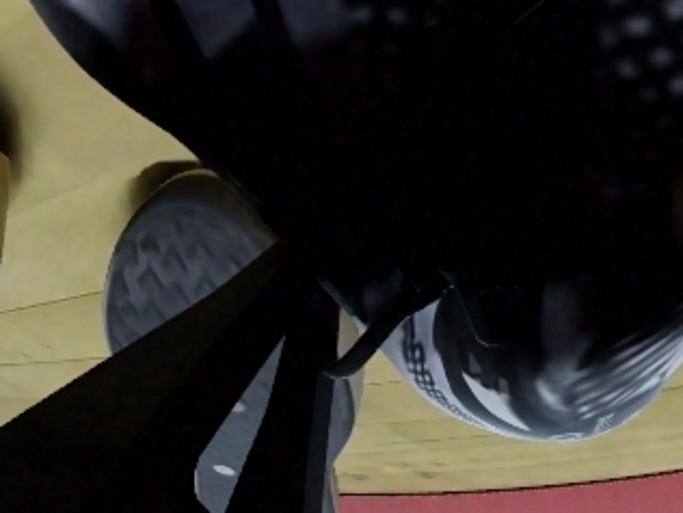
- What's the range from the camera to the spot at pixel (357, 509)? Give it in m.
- 0.685 m.
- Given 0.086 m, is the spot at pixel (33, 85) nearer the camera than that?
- No.
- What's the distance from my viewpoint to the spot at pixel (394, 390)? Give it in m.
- 0.360 m.
